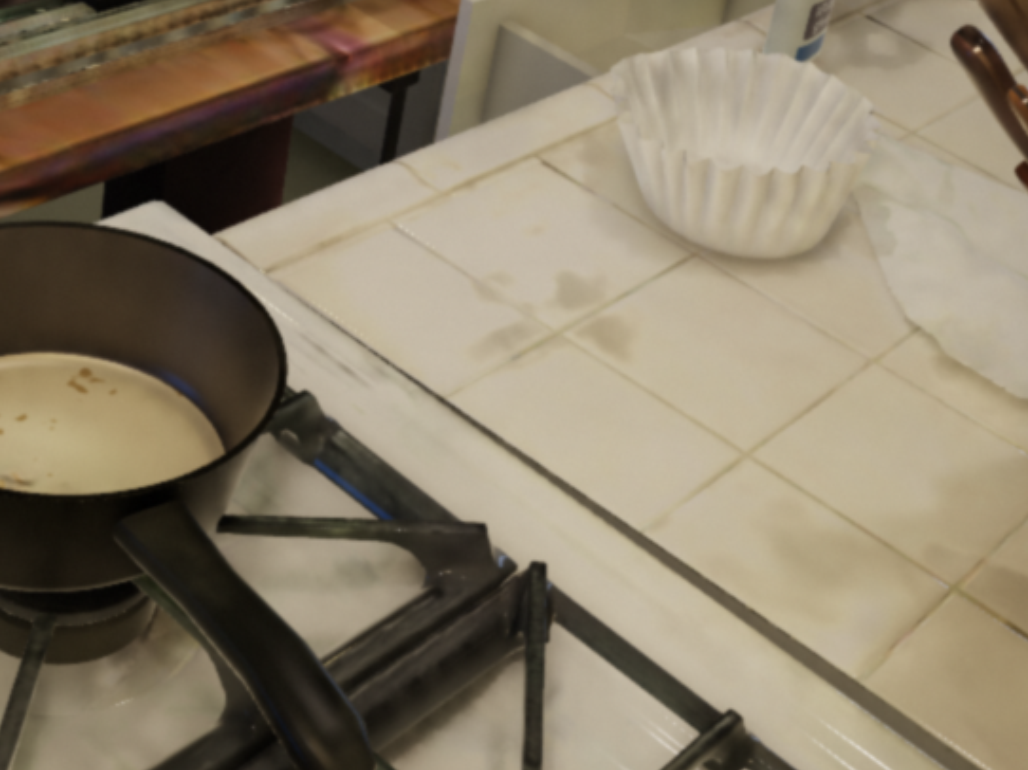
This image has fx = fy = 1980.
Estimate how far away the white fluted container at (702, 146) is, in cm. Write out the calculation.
Actual span ≈ 12.8 cm
Opposite edges: (627, 152), (872, 152)
Span in the image = 872 − 627 = 245 px
Depth = focal length × actual span / span in the image = 1980 × 12.8 / 245 = 103.4 cm
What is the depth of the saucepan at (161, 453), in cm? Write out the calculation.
Actual span ≈ 12.9 cm
Opposite edges: (79, 589), (256, 298)
Span in the image = √((256 − 79)² + (589 − 298)²) = 341 px
Depth = focal length × actual span / span in the image = 1980 × 12.9 / 341 = 74.9 cm
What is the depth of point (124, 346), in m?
0.797
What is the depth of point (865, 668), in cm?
78.6
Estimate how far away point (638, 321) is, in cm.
95.4
